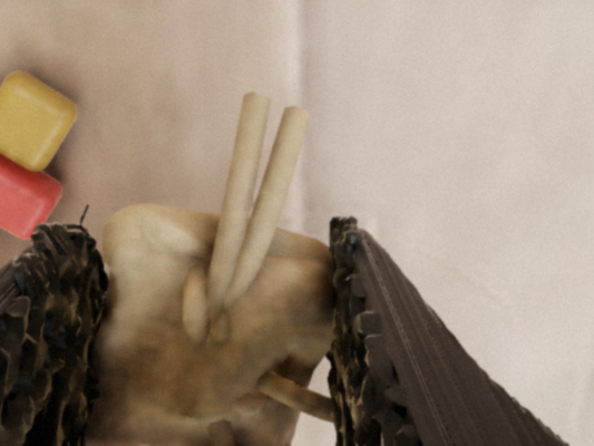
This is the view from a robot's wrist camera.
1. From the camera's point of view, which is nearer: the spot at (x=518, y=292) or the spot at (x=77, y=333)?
the spot at (x=77, y=333)
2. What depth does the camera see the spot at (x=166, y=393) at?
85 mm
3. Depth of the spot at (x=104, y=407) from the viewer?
89 mm
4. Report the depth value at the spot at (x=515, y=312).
178 mm
